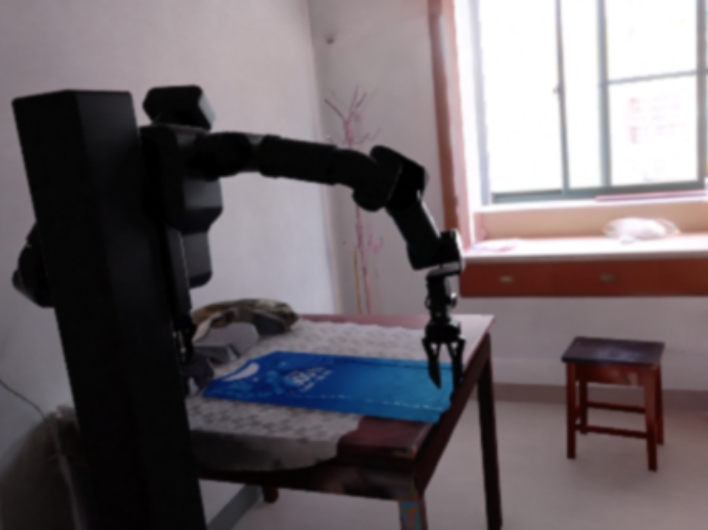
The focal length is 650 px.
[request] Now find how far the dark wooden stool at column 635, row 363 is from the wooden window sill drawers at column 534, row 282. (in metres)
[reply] 0.77 m
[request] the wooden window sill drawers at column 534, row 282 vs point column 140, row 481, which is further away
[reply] the wooden window sill drawers at column 534, row 282
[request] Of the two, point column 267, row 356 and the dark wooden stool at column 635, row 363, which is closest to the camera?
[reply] point column 267, row 356
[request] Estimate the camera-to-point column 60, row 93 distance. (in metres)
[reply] 1.19 m
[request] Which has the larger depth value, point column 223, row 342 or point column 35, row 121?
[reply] point column 223, row 342
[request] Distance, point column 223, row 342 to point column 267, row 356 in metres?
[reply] 0.15 m
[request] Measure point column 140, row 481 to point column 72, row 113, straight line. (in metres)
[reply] 0.73 m
